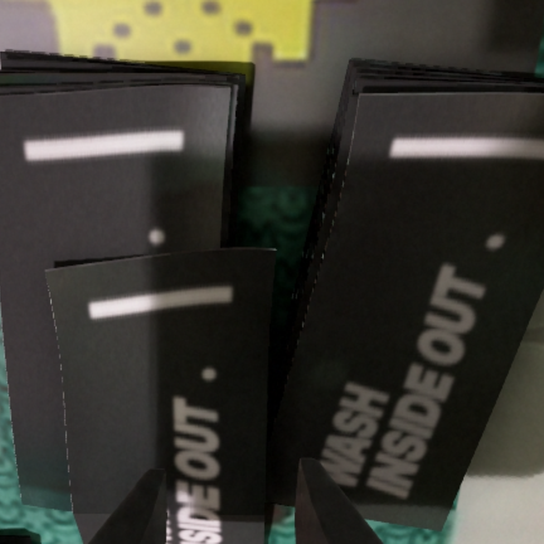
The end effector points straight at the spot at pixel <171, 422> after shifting 12 mm left and 5 mm up.
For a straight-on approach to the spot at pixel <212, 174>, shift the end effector 3 mm left and 54 mm up.
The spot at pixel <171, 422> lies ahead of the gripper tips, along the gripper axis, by 12 mm.
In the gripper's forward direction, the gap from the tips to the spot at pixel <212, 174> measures 13 mm.
